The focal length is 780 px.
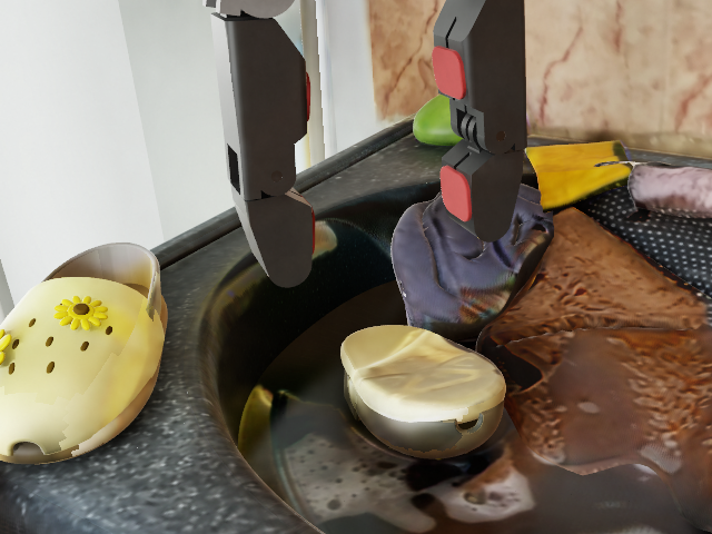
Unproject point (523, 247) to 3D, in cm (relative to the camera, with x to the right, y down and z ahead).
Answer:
(13.0, -1.5, 60.8)

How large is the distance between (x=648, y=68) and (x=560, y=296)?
9.93 inches

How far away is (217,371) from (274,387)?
0.085m

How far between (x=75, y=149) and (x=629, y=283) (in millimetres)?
934

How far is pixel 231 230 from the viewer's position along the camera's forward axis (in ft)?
1.976

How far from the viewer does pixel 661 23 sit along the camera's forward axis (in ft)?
2.228

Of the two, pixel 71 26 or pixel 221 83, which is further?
pixel 71 26

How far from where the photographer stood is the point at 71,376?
14.27 inches

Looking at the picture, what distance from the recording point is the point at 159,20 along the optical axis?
3.329 ft

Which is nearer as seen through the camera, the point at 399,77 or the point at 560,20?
the point at 560,20

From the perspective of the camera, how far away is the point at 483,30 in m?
0.412

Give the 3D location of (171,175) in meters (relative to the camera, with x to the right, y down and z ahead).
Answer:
(-0.266, -0.133, 1.131)

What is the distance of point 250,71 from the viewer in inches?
14.80

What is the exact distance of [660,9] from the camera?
0.675 metres

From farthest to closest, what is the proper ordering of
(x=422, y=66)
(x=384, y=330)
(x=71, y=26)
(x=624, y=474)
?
1. (x=71, y=26)
2. (x=422, y=66)
3. (x=384, y=330)
4. (x=624, y=474)

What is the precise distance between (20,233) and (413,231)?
3.519 ft

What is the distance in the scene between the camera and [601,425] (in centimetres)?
48.7
